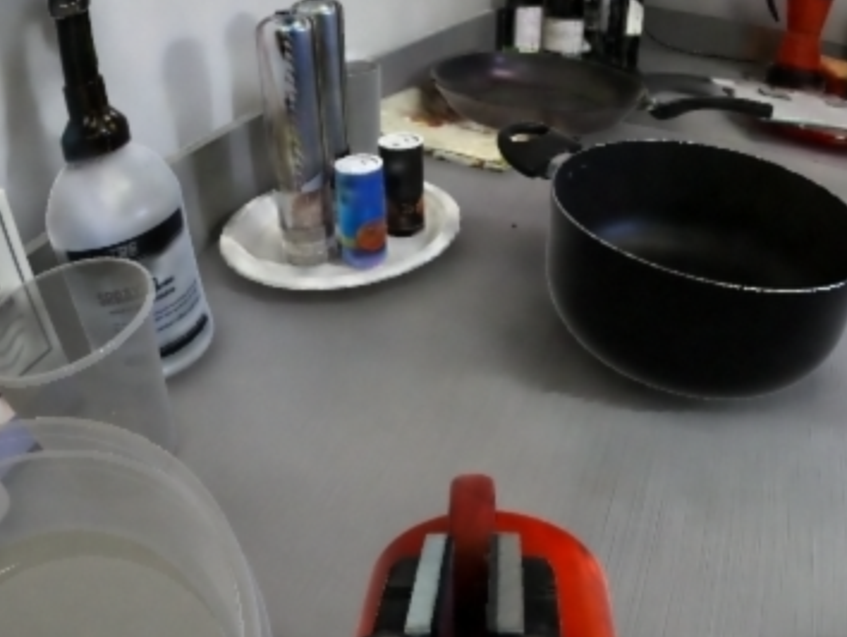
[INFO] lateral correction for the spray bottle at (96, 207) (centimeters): left by 24.6
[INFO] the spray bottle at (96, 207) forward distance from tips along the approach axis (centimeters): 21.8
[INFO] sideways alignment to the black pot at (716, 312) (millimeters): right by 128
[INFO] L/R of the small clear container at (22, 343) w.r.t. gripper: left
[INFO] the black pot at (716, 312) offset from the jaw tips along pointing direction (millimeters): 228
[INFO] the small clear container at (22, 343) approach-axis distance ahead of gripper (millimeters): 181
